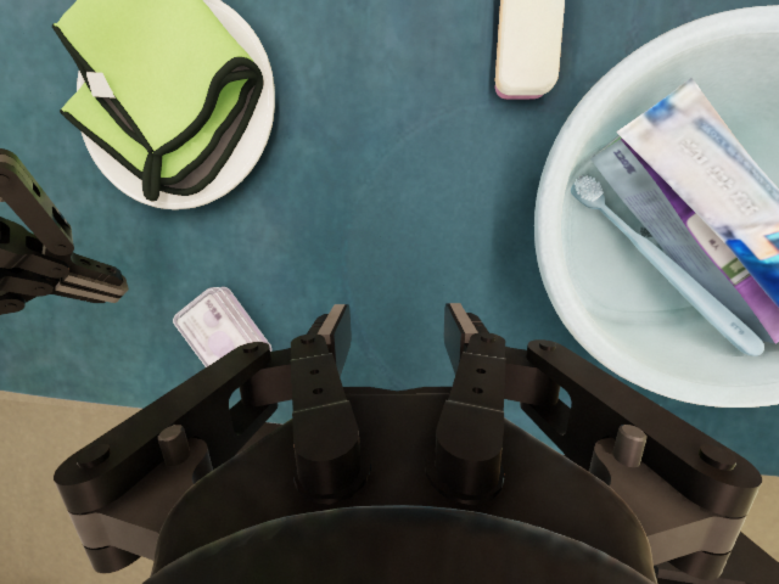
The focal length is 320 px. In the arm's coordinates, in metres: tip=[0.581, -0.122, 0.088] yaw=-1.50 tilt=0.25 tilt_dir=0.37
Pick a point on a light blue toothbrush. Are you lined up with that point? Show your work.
Light blue toothbrush: at (581, 190)
Spot straight below the gripper: (409, 296)
Gap right in the image ≈ 0.151 m
Gap up in the image ≈ 0.096 m
Image right, in the arm's axes = (cos(yaw), sin(yaw)) = (cos(-1.50), sin(-1.50)) = (0.071, -0.997)
Image up, in the arm's axes = (-sin(yaw), cos(yaw)) = (0.997, 0.071)
Move = gap right × image right + gap up × image up = 0.151 × (0.071, -0.997) + 0.096 × (0.997, 0.071) = (0.106, -0.144) m
New position = tip + move = (0.581, -0.122) + (0.106, -0.144) = (0.687, -0.266) m
Length of the move = √(0.106² + (-0.144)²) = 0.179 m
Lined up (within 0.02 m)? 0.179 ≥ 0.02, so no
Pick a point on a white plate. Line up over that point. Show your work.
White plate: at (241, 161)
Spot straight below the gripper: (409, 296)
Gap right in the image ≈ -0.161 m
Gap up in the image ≈ 0.133 m
Image right, in the arm's axes = (cos(yaw), sin(yaw)) = (cos(-1.50), sin(-1.50)) = (0.071, -0.997)
Image up, in the arm's axes = (-sin(yaw), cos(yaw)) = (0.997, 0.071)
Move = gap right × image right + gap up × image up = -0.161 × (0.071, -0.997) + 0.133 × (0.997, 0.071) = (0.121, 0.170) m
New position = tip + move = (0.581, -0.122) + (0.121, 0.170) = (0.702, 0.048) m
Length of the move = √(0.121² + 0.170²) = 0.209 m
Lined up before the move (within 0.02 m)? 0.209 ≥ 0.02, so no
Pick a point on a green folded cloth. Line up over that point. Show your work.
Green folded cloth: at (197, 96)
Spot straight below the gripper: (409, 296)
Gap right in the image ≈ -0.192 m
Gap up in the image ≈ 0.186 m
Image right, in the arm's axes = (cos(yaw), sin(yaw)) = (cos(-1.50), sin(-1.50)) = (0.071, -0.997)
Image up, in the arm's axes = (-sin(yaw), cos(yaw)) = (0.997, 0.071)
Move = gap right × image right + gap up × image up = -0.192 × (0.071, -0.997) + 0.186 × (0.997, 0.071) = (0.172, 0.205) m
New position = tip + move = (0.581, -0.122) + (0.172, 0.205) = (0.753, 0.083) m
Length of the move = √(0.172² + 0.205²) = 0.268 m
Lined up before the move (within 0.02 m)? 0.268 ≥ 0.02, so no
